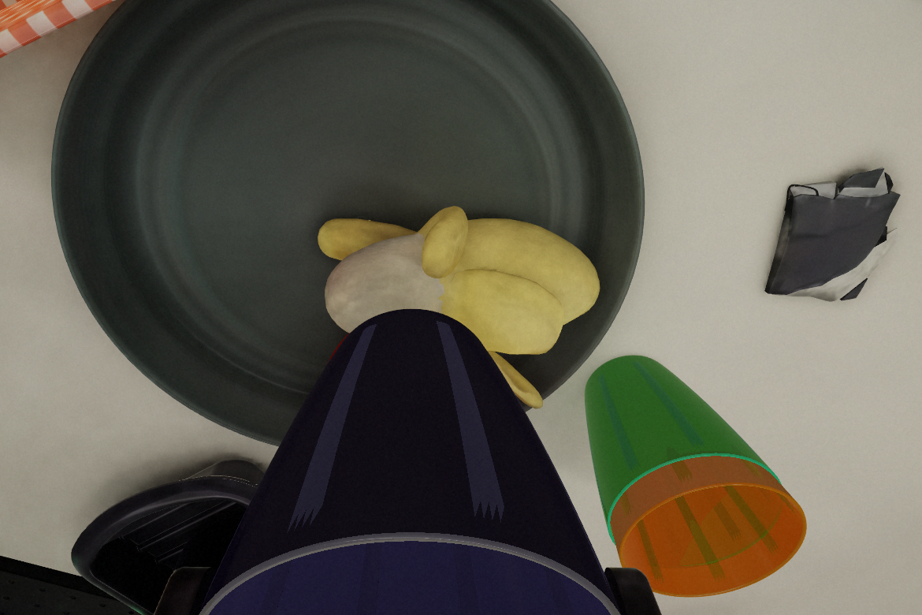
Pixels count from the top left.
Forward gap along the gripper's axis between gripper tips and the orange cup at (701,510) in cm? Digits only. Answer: 10.4
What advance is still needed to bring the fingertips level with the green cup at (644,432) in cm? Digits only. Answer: 10.1
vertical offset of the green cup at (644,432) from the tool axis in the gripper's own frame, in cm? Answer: 7.2 down
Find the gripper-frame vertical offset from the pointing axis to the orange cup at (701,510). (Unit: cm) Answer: 12.9 down
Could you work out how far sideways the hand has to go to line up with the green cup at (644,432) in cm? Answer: 10.6 right
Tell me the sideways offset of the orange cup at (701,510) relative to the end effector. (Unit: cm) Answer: 14.7 right
